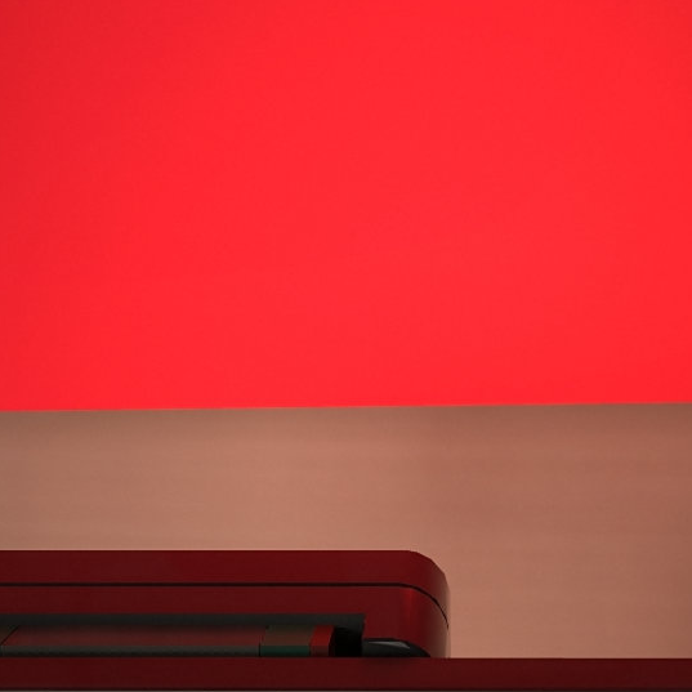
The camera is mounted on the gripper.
> Tell me the end-effector-frame translation to the point at (416, 316).
9 millimetres to the left, 35 millimetres up, 73 millimetres forward
> In this wrist-cam shot, is the point at (402, 300) right of the fingers? Write 1 for yes and 0 for no.
0
> in the cam frame, jaws up or down toward the point at (402, 300)
Up
> Moving forward 200 millimetres along where it's aimed, does the hand stay short of the point at (402, 300)? Write 1 for yes and 0 for no.
0
